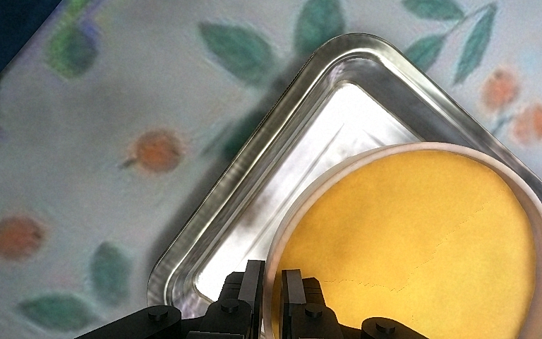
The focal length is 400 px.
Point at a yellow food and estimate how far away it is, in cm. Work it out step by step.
Location: (478, 286)
Edge pixels: (427, 261), (536, 261)
Size in pixels = 536 - 427 = 109 px
Real size ≈ 4.5 cm
Depth = focal length × real size / size in pixels = 400 × 4.5 / 109 = 16.5 cm
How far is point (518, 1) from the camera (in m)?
0.218
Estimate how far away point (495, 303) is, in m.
0.162
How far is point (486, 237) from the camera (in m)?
0.156
